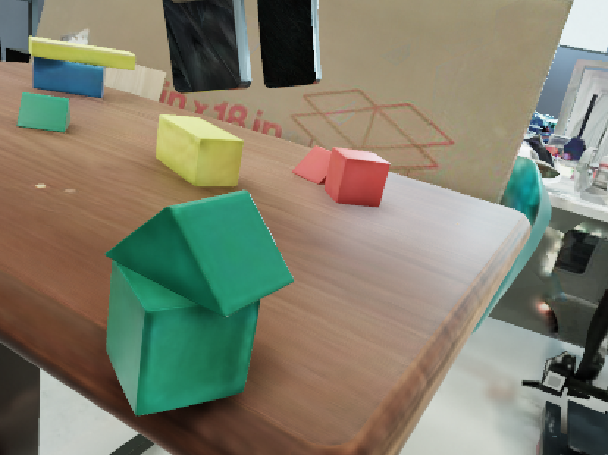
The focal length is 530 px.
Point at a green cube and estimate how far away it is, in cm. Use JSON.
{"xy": [194, 364], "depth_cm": 12.9}
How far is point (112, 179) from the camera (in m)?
0.291
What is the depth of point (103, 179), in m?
0.288
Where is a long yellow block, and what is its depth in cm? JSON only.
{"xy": [90, 52], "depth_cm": 49.5}
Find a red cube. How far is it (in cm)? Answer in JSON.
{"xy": [351, 168], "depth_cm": 32.3}
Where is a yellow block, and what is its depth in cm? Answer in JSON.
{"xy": [176, 135], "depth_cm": 31.9}
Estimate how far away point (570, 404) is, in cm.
139.5
